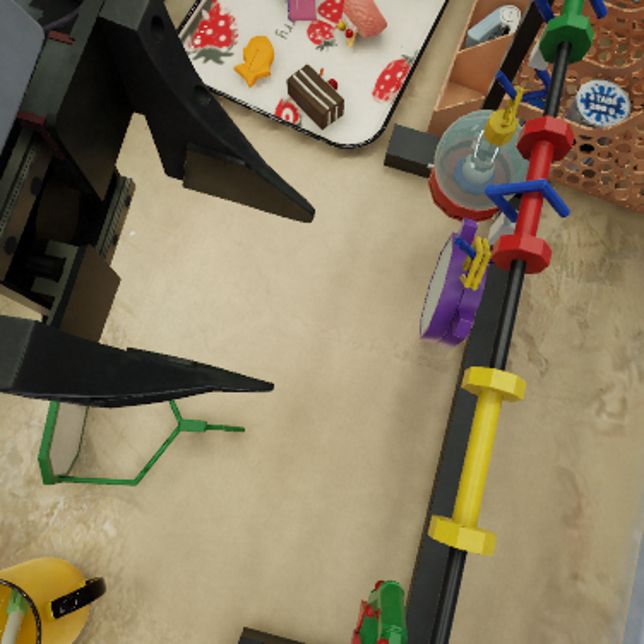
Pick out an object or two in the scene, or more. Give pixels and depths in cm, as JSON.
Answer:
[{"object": "purple octagonal ornament", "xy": [446, 288], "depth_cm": 32.2}, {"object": "hanging rack", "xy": [435, 586], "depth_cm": 43.6}, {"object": "swing", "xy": [60, 429], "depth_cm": 43.1}, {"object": "pink round sweet", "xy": [355, 17], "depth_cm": 56.8}]

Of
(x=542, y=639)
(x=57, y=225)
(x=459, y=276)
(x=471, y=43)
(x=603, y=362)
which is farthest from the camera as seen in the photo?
(x=471, y=43)

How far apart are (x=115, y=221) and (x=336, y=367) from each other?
30.8 centimetres

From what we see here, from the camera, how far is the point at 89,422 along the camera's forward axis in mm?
492

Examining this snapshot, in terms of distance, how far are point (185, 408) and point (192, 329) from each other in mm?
81

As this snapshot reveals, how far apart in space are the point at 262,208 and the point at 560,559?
446 millimetres

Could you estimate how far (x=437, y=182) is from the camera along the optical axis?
1.368 ft

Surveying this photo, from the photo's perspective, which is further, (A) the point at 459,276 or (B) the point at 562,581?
(B) the point at 562,581

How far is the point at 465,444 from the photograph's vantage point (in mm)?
468

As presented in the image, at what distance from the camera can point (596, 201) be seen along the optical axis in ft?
1.816

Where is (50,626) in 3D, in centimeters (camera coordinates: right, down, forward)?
(-20.5, 23.2, 38.1)

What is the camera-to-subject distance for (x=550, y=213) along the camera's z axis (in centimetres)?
54.9

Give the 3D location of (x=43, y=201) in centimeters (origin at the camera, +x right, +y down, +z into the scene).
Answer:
(-9.9, -4.3, 18.4)

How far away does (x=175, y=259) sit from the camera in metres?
0.534

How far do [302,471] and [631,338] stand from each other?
0.389m

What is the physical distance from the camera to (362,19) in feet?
1.856

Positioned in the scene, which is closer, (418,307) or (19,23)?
(19,23)

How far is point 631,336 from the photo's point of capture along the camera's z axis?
512mm
